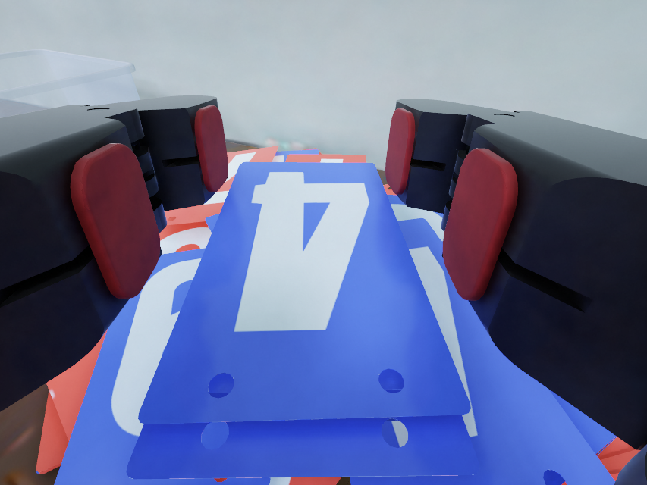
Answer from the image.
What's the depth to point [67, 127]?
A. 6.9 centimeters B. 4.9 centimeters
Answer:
A.
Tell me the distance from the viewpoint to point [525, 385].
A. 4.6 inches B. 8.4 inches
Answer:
A.
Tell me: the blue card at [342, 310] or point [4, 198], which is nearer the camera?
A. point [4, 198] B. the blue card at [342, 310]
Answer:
A.
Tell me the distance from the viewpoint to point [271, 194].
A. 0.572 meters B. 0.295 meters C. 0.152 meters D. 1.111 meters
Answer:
C.
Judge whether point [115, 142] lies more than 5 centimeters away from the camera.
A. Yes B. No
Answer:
A.
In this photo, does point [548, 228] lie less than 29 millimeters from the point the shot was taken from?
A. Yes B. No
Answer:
B.
